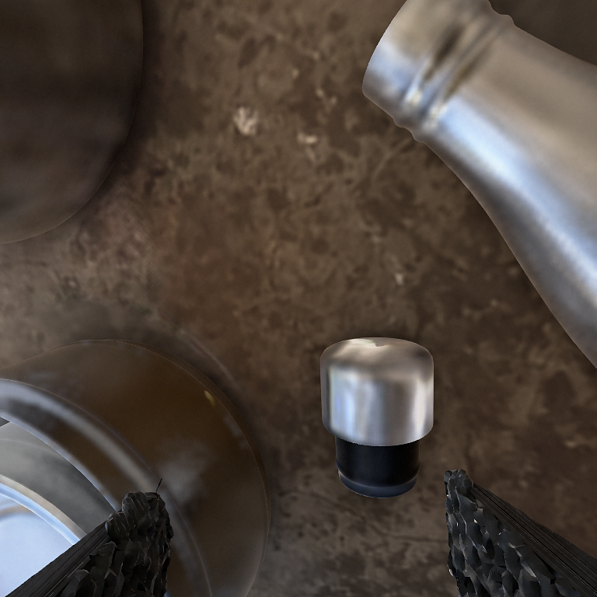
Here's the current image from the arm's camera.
Report the bottle cap's offset above or below the gripper's aim line in the gripper's own frame.
=> Up 0.006 m.
The gripper needs to line up with the bottle cap; what side-to-side move does that take?
=> Right 0.028 m.
The gripper needs to line up with the spot at pixel (246, 451); what side-to-side move does that take?
=> Left 0.020 m.
How far apart are the jaw tips and the spot at pixel (553, 480)?
=> 0.111 m.
How far ahead of your fingertips is the bottle cap, counting only the way the gripper faces?
=> 0.041 m.
Distance of the spot at pixel (246, 451) from the lens?
=> 0.169 m.
In a straight line, how far is the spot at pixel (291, 504) from the fingertips?
=> 0.104 m.
